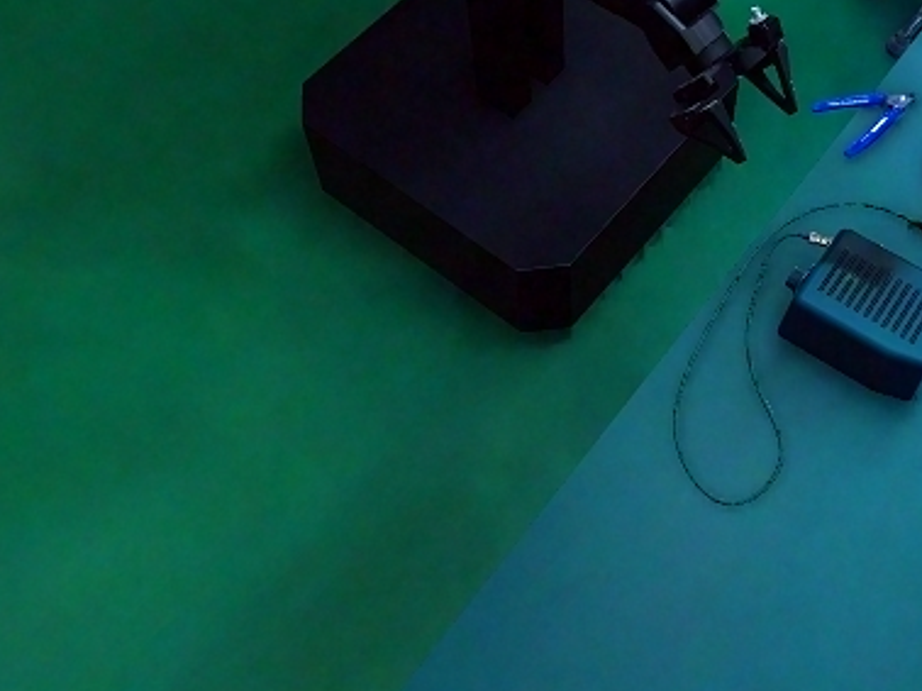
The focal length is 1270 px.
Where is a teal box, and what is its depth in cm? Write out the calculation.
Pixel: (864, 289)
Edges: (834, 368), (897, 254)
Apparent span = √((897 - 834)² + (368 - 254)²) = 130 px
True span ≈ 14.5 cm
Distance from the camera = focal length × true span / apparent span = 1270 × 14.5 / 130 = 141.7 cm
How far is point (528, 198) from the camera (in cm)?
210.7
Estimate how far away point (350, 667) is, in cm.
191.2
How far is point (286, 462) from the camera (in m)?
2.10
